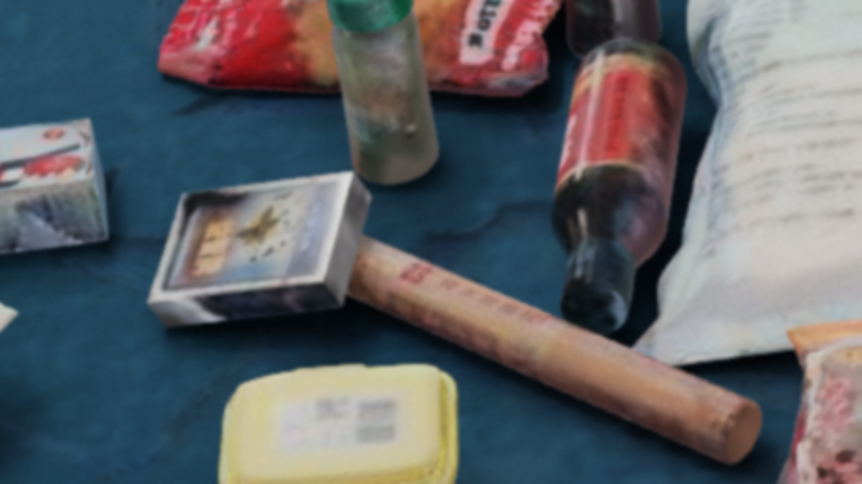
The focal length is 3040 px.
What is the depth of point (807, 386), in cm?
115.6
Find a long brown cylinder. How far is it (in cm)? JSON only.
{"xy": [595, 380], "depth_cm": 122.3}
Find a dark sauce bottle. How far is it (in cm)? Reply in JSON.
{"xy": [622, 113], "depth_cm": 130.4}
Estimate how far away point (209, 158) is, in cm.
142.4
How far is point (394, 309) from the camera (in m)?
1.294
